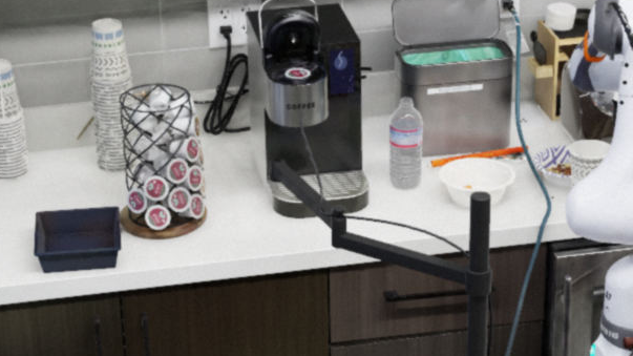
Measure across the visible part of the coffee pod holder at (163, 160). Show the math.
True size ≈ 31.2 cm
Edge pixels: (163, 84), (163, 239)
Apparent size = 239 − 84 = 155 px
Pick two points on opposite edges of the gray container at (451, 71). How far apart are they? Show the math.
True size ≈ 24.8 cm
Edge pixels: (394, 73), (512, 69)
Apparent size = √((512 − 394)² + (73 − 69)²) = 118 px
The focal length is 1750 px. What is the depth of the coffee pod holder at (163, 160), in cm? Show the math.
Depth = focal length × true size / apparent size = 1750 × 31.2 / 155 = 352.3 cm
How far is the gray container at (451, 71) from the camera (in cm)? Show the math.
Depth = focal length × true size / apparent size = 1750 × 24.8 / 118 = 367.8 cm
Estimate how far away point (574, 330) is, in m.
3.554
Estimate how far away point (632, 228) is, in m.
2.903
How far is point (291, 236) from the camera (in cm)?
347.9
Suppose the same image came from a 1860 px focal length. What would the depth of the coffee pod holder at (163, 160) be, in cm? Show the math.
Depth = focal length × true size / apparent size = 1860 × 31.2 / 155 = 374.4 cm
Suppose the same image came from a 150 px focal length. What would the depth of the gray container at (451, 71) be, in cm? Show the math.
Depth = focal length × true size / apparent size = 150 × 24.8 / 118 = 31.5 cm
